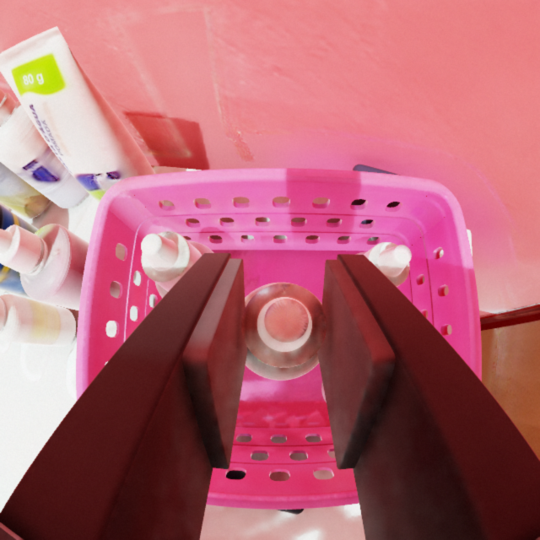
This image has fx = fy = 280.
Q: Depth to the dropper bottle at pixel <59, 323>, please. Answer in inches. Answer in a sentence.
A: The camera sees the dropper bottle at pixel <59, 323> at a depth of 5.0 in.
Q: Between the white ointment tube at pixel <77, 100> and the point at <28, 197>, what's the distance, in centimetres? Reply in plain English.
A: Straight-line distance, the white ointment tube at pixel <77, 100> to the point at <28, 197>: 14.0 cm.
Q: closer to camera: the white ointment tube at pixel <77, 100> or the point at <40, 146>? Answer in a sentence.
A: Of the white ointment tube at pixel <77, 100> and the point at <40, 146>, the one in front from the camera's view is the white ointment tube at pixel <77, 100>.
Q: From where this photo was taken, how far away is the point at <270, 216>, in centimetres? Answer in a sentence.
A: The range from the camera to the point at <270, 216> is 12.2 cm.
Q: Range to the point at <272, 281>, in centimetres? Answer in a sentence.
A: Relative to the camera, the point at <272, 281> sits at a depth of 14.8 cm.
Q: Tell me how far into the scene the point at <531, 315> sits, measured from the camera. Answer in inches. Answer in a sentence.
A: The point at <531, 315> has a depth from the camera of 14.1 in.
